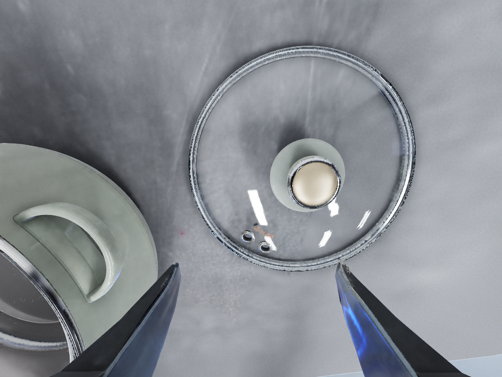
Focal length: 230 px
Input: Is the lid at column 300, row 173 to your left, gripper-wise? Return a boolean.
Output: False
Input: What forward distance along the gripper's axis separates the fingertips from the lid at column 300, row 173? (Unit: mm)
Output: 78 mm.
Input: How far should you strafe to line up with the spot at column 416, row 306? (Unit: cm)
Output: Right 21 cm.
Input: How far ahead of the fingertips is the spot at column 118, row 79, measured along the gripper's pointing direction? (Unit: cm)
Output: 16 cm.
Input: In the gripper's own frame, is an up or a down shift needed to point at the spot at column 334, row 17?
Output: Up.
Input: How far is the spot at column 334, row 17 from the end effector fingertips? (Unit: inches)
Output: 9 in.
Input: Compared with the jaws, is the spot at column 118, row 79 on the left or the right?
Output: Left.
